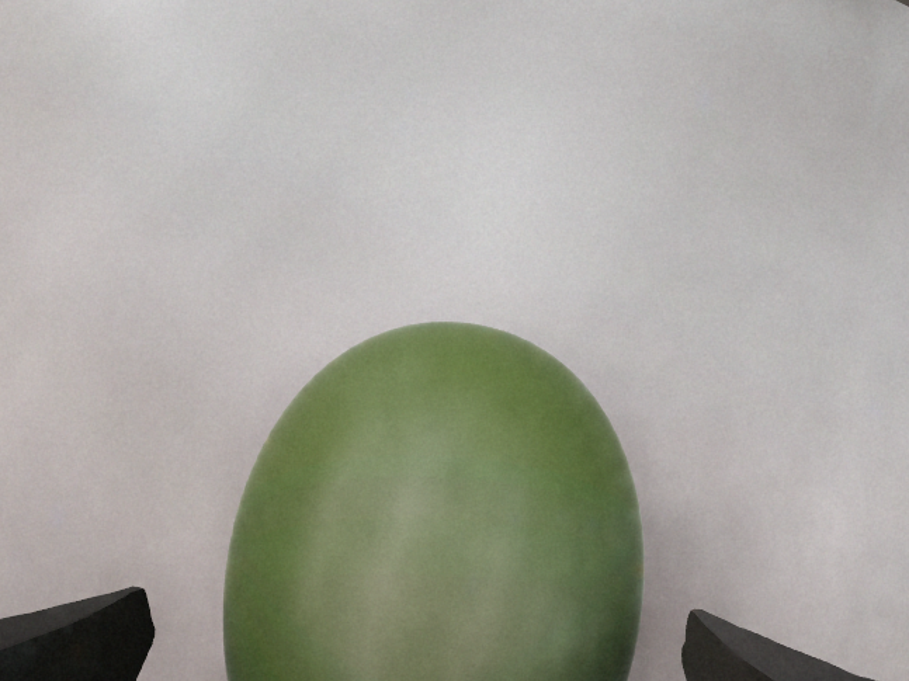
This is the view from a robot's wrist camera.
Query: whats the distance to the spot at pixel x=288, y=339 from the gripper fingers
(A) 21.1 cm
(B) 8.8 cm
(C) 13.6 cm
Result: B
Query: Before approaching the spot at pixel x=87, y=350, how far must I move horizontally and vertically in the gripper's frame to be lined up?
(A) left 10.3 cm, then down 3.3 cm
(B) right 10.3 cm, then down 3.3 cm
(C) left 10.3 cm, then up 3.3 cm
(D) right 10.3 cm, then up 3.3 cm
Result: C
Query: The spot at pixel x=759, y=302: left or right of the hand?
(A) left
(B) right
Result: B
